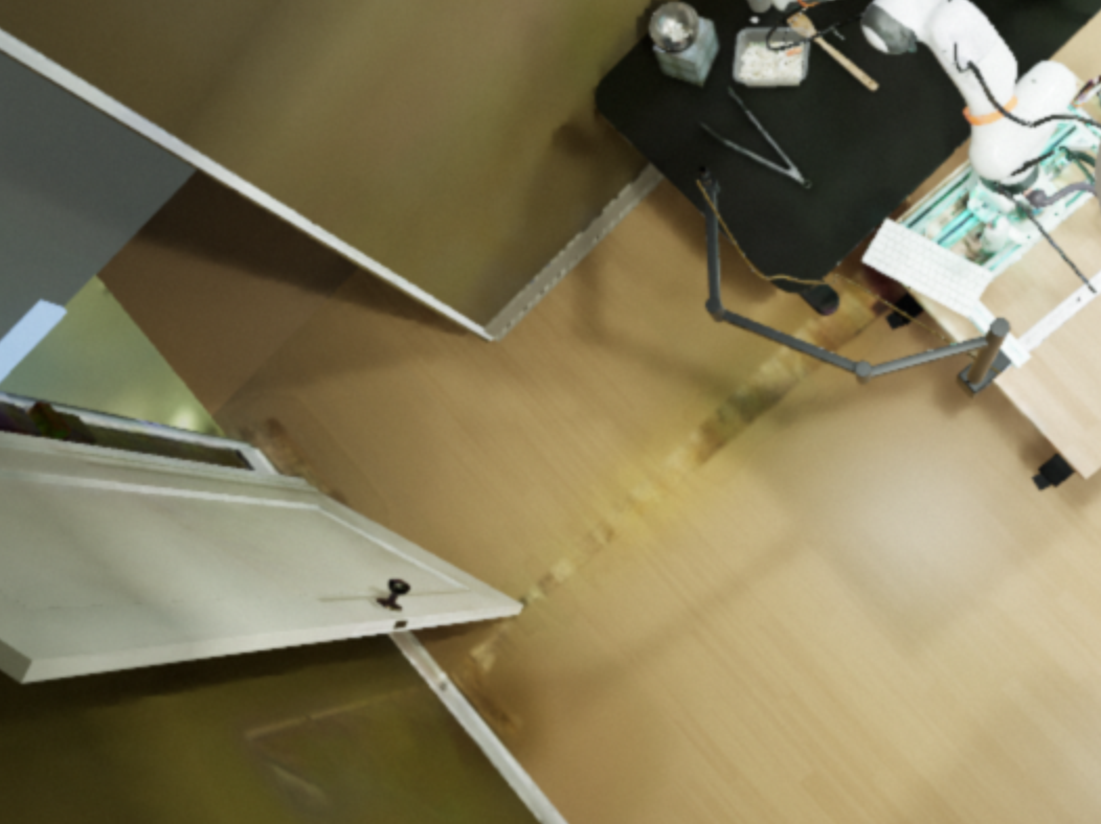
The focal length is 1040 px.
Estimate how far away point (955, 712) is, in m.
3.043
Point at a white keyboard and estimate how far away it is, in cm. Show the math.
Pixel: (932, 277)
Endpoints: (873, 239), (979, 294)
Span in the image = √((979 − 873)² + (294 − 239)²) = 119 px
Actual span ≈ 27.8 cm
Distance from the camera = focal length × actual span ÷ span in the image = 1040 × 27.8 ÷ 119 = 243.0 cm
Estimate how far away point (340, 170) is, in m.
2.274
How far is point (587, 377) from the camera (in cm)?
338.1
